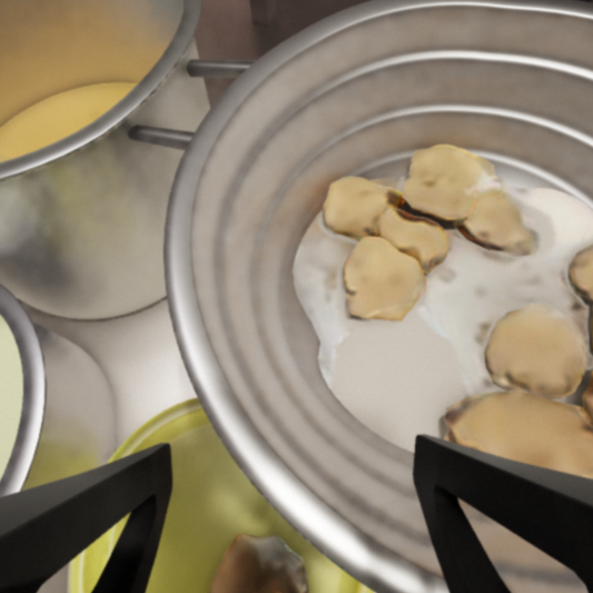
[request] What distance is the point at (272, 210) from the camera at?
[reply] 11.0 inches.
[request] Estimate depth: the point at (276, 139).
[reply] 10.6 inches.
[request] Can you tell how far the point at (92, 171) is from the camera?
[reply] 10.9 inches.
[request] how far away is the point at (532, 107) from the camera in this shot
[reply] 12.0 inches.
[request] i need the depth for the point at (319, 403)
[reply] 9.5 inches.
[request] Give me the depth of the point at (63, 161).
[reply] 10.2 inches.
